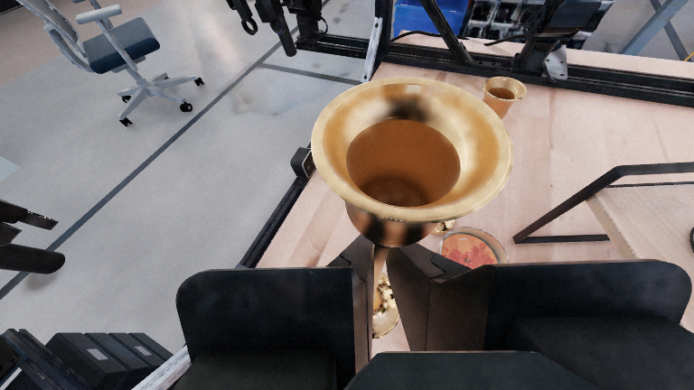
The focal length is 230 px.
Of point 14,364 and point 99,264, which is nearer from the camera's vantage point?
point 14,364

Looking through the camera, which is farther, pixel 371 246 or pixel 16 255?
pixel 16 255

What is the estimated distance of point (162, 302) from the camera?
1.158 metres

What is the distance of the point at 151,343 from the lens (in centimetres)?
44.2

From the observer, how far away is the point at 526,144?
1.495 ft

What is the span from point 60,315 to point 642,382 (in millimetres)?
1973

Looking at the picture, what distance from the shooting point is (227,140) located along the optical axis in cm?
174.9

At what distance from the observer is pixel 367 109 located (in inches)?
1.87

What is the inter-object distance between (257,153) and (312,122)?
1.580ft

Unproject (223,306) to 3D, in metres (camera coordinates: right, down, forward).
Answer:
(-0.020, 0.018, 0.036)

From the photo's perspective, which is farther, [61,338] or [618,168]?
[61,338]

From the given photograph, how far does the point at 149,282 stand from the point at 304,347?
164.3 centimetres

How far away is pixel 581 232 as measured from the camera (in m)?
0.358

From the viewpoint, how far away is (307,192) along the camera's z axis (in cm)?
43.7

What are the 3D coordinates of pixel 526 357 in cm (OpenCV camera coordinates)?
(1.7, 1.5, 2.1)

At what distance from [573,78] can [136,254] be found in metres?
1.998

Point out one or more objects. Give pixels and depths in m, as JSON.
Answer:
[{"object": "gold candle stick holder", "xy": [381, 162], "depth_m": 0.060}, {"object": "orange candle", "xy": [483, 235], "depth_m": 0.285}]

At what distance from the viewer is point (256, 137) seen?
5.712 ft
